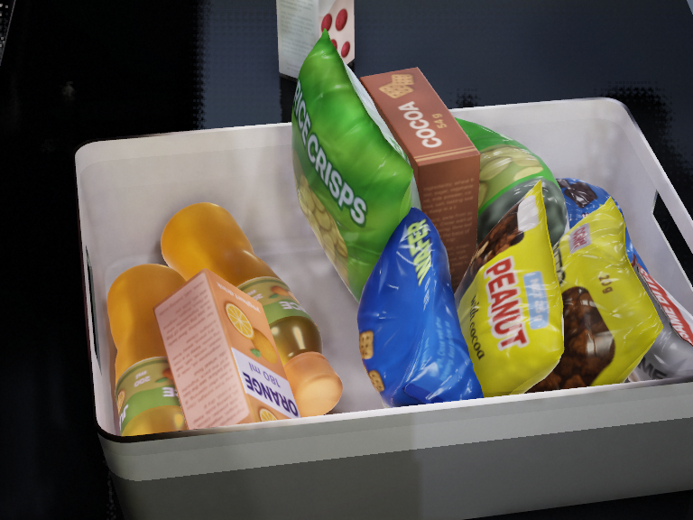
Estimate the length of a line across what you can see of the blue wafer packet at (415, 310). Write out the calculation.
True span ≈ 5.1 cm
Edges: (358, 325), (454, 300)
Apparent span = √((454 - 358)² + (325 - 300)²) = 99 px
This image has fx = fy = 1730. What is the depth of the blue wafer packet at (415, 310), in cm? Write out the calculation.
Depth = focal length · true span / apparent span = 1730 · 5.1 / 99 = 89.1 cm
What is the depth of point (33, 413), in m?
0.94
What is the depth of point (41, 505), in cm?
88.7
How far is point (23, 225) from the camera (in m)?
1.09
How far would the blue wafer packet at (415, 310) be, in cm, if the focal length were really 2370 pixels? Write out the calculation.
Depth = focal length · true span / apparent span = 2370 · 5.1 / 99 = 122.1 cm
